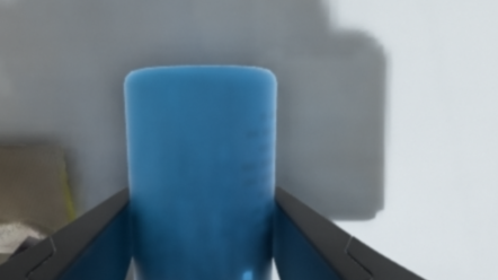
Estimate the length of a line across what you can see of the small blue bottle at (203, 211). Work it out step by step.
True span: about 3.9 cm
Endpoints: (130, 211), (273, 211)
Apparent span = 273 - 130 = 143 px
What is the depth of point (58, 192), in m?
0.130
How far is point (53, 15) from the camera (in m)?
0.119
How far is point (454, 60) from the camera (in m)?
0.121
